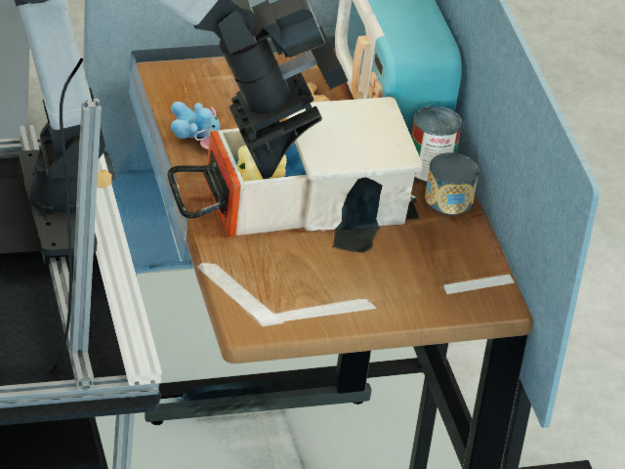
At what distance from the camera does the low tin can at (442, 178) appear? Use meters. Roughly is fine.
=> The depth is 3.3 m.
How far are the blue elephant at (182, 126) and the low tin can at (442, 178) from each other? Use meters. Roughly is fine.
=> Straight line: 0.4 m.
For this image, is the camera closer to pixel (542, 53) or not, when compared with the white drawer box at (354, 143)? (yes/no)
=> no
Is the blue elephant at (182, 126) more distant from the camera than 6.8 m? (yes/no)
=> no
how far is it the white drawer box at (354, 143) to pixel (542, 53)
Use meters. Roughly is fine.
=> About 1.6 m, straight-line.
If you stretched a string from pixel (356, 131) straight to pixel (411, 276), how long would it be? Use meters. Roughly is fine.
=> Just about 0.2 m.
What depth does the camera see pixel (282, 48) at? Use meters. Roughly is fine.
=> The camera is 3.1 m from pixel (282, 48).
